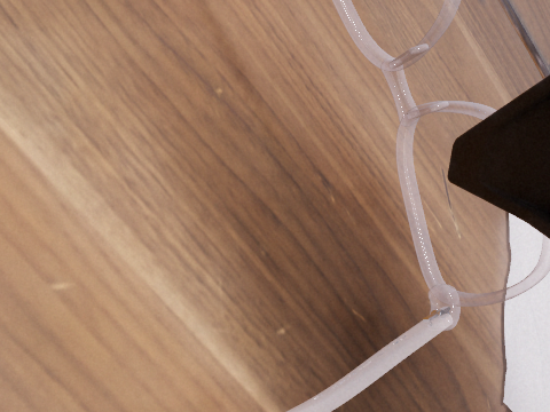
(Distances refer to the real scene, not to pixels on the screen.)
Operator: How far do you reckon point (79,373) is from point (407,271)? Use a full sentence.
Robot: Measured point to point, point (79,373) and point (407,271) are 17 cm apart.
Operator: How far do you reckon point (96,33) is from point (277,38)? Use a full sentence.
Robot: Measured point to point, point (96,33) and point (277,38) are 9 cm apart.
Operator: How far do you reckon point (54,150) is from point (149,238)? Use a full sentence.
Robot: Measured point to point, point (54,150) and point (149,238) are 4 cm apart.
Operator: Point (79,373) — depth? Use a full sentence.
Robot: Point (79,373) lies at roughly 18 cm from the camera.
Operator: I'm trying to figure out how much farther back point (407,271) is than point (54,150). Any idea? Use a full sentence.
Robot: The front-to-back separation from point (54,150) back to point (407,271) is 11 cm.
Operator: Looking at this photo, would you say point (149,238) is nearer to the camera than point (277,38)? Answer yes or no.
Robot: Yes
Operator: Find the depth of point (96,33). Use a full sentence.
Robot: Relative to the camera, point (96,33) sits at a depth of 21 cm.
